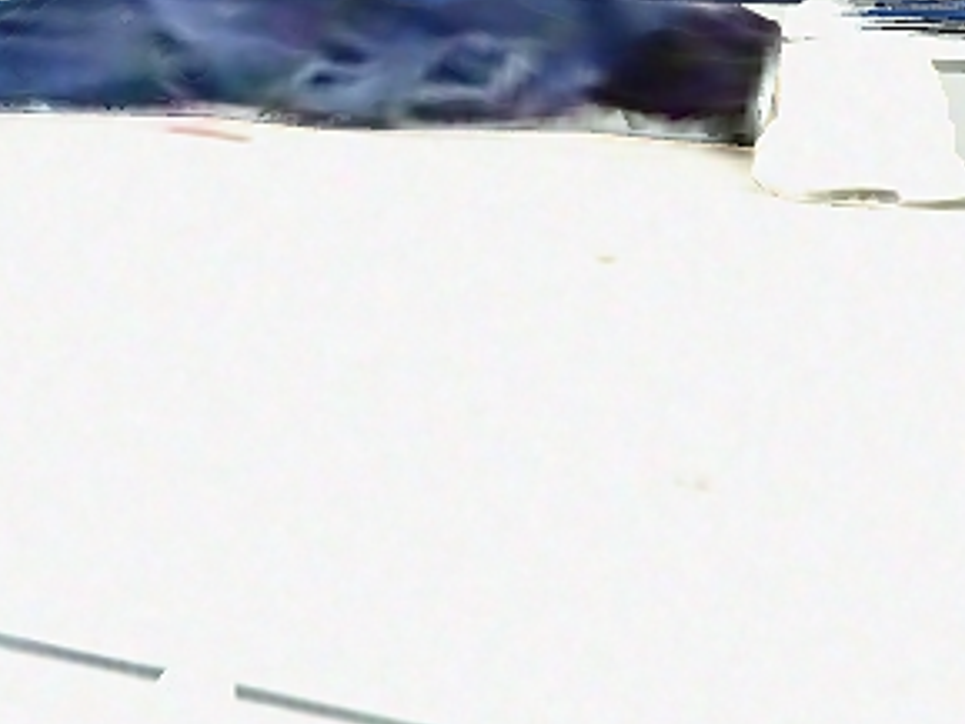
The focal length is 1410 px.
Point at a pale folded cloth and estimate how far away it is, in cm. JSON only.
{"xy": [883, 138], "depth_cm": 121.4}
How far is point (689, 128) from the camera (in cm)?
131.1
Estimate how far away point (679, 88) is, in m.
1.367
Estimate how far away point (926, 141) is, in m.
1.193
